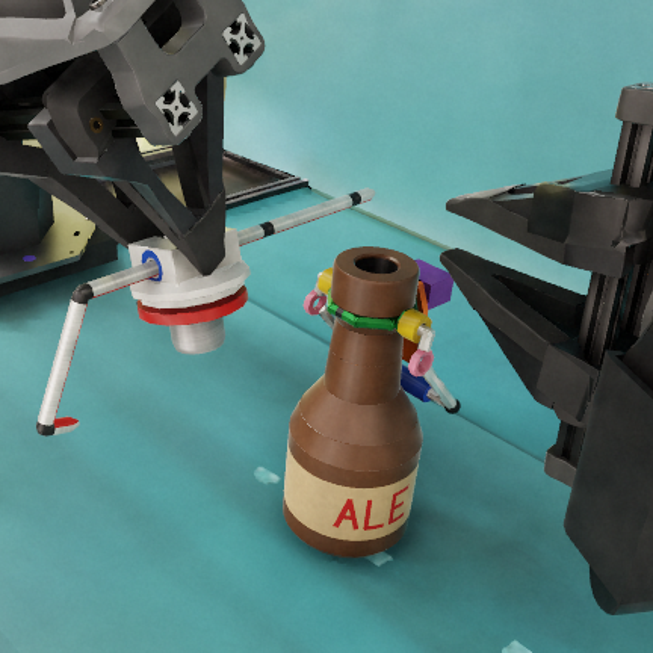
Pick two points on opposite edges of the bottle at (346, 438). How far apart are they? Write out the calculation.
Physical size ≈ 7.3 cm
Edge pixels: (288, 428), (420, 452)
Size in pixels = sqrt((420 - 288)^2 + (452 - 428)^2) = 134 px
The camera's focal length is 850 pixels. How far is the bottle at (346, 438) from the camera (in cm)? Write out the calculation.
Distance = focal length * physical size / size in pixels = 850 * 7.3 / 134 = 46.3 cm
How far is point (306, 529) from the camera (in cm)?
48.6
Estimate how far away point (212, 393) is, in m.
0.626
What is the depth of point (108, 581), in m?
0.465
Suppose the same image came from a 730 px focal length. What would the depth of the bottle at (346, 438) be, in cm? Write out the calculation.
Distance = focal length * physical size / size in pixels = 730 * 7.3 / 134 = 39.8 cm
